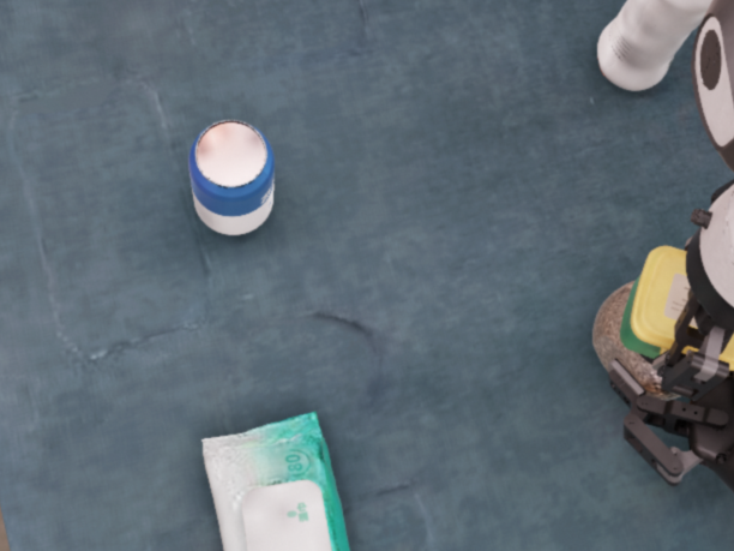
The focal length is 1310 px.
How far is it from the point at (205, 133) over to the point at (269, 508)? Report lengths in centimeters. About 28.0 cm, straight-line.
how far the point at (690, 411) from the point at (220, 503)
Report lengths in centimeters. Close to 35.8 cm.
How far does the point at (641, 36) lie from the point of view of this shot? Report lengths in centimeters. Looks like 103.7 cm.
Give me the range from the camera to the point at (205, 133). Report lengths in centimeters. That's 97.0 cm.
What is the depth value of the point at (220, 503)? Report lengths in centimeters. That's 98.0 cm.
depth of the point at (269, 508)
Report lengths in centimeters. Close to 96.9 cm.
